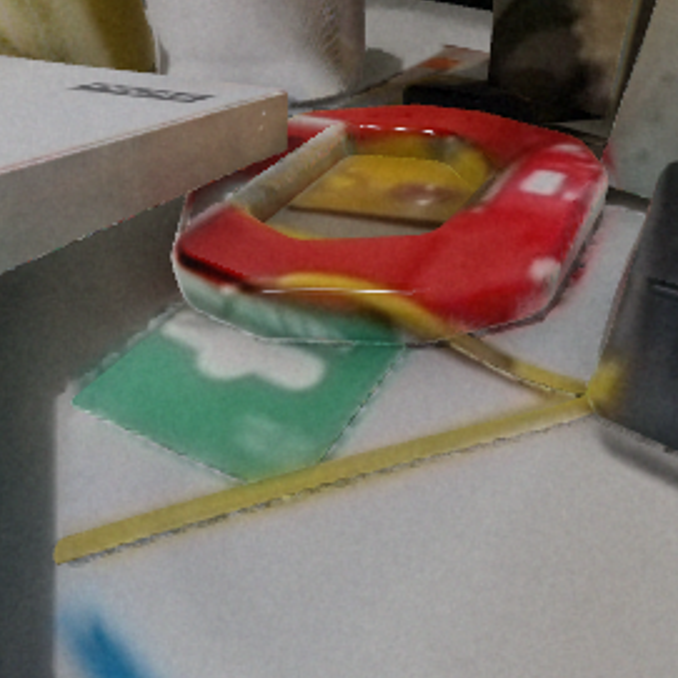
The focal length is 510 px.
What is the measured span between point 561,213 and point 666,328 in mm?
31

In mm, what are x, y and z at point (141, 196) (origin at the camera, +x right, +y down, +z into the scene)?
(-25, -20, 73)

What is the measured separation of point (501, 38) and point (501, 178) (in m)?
0.057

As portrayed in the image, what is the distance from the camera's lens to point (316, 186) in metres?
0.098

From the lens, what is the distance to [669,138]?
7.7cm

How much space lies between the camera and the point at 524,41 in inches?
4.19

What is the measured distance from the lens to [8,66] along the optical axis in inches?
4.38

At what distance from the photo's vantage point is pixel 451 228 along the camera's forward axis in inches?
2.78

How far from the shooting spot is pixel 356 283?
0.212 feet

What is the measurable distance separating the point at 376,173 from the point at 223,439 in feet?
0.201

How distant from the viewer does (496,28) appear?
11.0 cm

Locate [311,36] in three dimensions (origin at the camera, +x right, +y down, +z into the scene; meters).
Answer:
(-0.006, -0.079, 0.125)

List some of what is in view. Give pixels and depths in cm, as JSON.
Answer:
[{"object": "green card", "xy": [186, 364], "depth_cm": 7.2}]

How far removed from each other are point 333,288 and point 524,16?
0.296 ft

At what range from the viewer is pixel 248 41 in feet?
0.406
